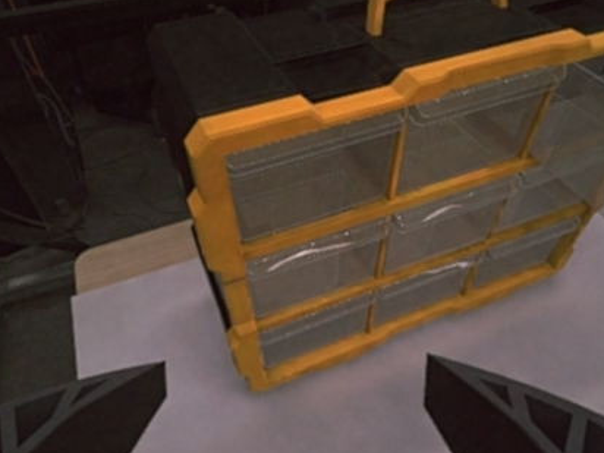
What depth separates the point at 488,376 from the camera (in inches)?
4.03

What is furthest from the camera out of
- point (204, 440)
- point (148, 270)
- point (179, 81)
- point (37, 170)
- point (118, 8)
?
point (37, 170)

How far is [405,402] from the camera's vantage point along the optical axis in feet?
1.441

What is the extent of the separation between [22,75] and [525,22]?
150.1cm

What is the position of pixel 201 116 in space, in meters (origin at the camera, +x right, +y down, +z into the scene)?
(-0.054, -0.058, 0.236)

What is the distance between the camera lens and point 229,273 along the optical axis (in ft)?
0.979

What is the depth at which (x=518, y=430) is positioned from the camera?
0.078 m

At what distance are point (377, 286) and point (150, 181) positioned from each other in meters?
1.661

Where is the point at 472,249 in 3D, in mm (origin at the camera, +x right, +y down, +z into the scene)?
(162, 23, 425)

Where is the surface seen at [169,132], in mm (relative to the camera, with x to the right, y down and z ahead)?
(-93, -65, 309)

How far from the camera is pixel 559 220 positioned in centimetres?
45.5

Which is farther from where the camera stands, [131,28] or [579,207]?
[131,28]

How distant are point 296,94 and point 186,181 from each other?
3.35 inches

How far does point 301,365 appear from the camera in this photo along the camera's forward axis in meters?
0.444

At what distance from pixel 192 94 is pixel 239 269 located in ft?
0.380

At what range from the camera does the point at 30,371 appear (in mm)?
1275

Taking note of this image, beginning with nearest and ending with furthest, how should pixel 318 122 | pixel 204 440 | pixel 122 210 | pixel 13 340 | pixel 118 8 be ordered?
pixel 318 122 → pixel 204 440 → pixel 118 8 → pixel 13 340 → pixel 122 210

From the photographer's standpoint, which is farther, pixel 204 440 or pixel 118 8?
pixel 118 8

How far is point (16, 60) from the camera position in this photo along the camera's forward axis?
4.367 feet

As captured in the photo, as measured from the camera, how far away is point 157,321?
51.0 cm

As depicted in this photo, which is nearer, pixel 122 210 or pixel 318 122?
pixel 318 122

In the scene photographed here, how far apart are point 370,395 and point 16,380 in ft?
4.076

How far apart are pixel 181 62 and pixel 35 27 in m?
0.914
